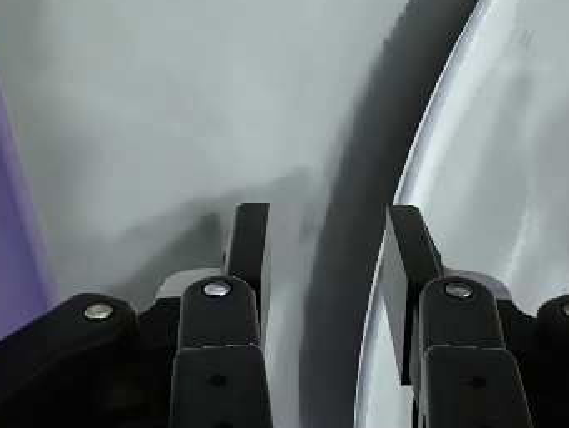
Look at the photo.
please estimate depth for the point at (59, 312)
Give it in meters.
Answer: 0.117 meters
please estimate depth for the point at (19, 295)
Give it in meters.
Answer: 0.146 meters
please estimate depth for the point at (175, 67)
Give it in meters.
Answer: 0.148 meters
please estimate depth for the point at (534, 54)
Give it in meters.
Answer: 0.292 meters
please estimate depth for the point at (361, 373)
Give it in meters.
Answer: 0.192 meters
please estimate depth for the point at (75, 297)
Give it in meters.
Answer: 0.121 meters
